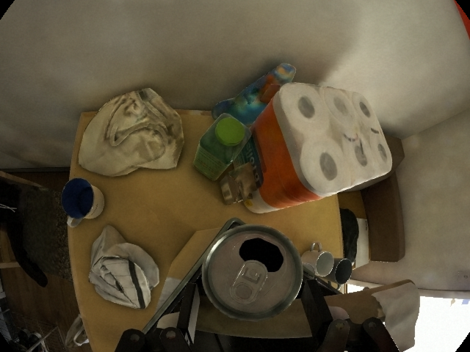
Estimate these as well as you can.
<question>How much jaw opening does the small brown cardboard box at (233, 185) require?</question>
<answer>About 76 mm</answer>
